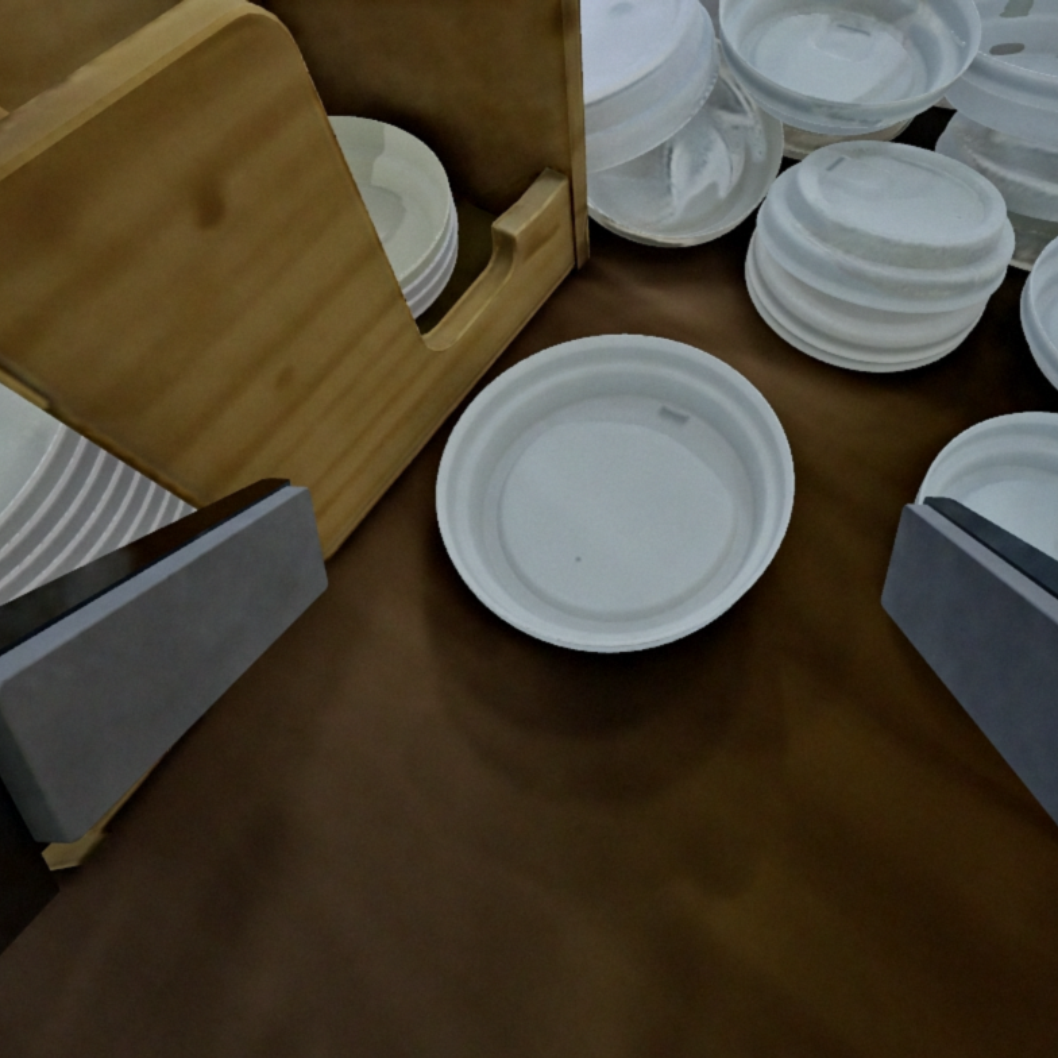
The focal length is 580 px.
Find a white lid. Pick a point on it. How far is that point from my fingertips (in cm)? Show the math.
Where the fingertips would meet: pixel (603, 546), depth ≈ 9.1 cm
White lid: pixel (900, 207), depth ≈ 17.9 cm
Forward = object depth − fingertip depth = 17.9 − 9.1 = 8.8 cm
Right of the fingertips ≈ 9.1 cm
Down from the fingertips ≈ -10.4 cm
Distance = √(forward² + right² + down²) = √(8.8² + 9.1² + (-10.4)²) = 16.4 cm
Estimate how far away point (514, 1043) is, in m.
0.125
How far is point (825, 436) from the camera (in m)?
0.181
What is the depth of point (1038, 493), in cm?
17.0
